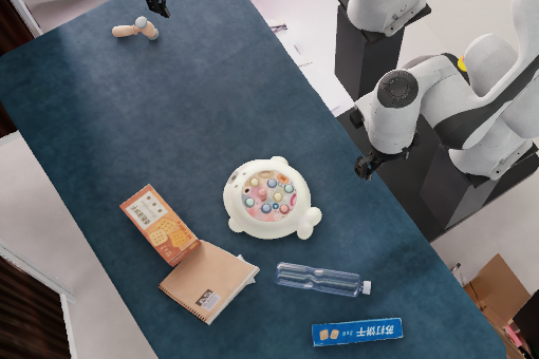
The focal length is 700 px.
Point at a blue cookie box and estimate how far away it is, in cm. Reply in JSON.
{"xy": [363, 328], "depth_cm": 165.5}
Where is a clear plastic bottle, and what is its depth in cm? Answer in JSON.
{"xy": [291, 275], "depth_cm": 167.5}
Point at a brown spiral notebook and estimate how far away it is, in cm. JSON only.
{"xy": [203, 283], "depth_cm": 165.0}
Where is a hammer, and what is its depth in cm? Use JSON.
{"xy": [142, 27], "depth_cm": 184.1}
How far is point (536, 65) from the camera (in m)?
1.187
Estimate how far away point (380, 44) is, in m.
1.995
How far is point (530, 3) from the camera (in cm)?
117.7
